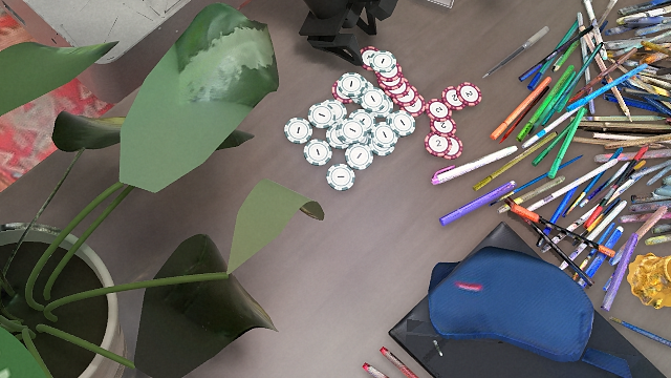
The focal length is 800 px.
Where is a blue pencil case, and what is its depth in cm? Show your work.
Position in the image: (528, 311)
Endpoints: (430, 284), (593, 317)
Size in the image = √((593 - 430)² + (317 - 284)²) = 166 px
Actual size ≈ 21.6 cm
Depth = focal length × actual size / size in the image = 800 × 21.6 / 166 = 104.1 cm
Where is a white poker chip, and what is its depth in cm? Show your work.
Position in the image: (353, 80)
Endpoints: (337, 84), (364, 84)
Size in the image = 364 - 337 = 27 px
Actual size ≈ 3.9 cm
Depth = focal length × actual size / size in the image = 800 × 3.9 / 27 = 115.6 cm
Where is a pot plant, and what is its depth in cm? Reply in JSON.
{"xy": [206, 308], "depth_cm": 74.7}
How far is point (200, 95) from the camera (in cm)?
70.8
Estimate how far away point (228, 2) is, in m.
1.890
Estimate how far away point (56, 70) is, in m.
0.766
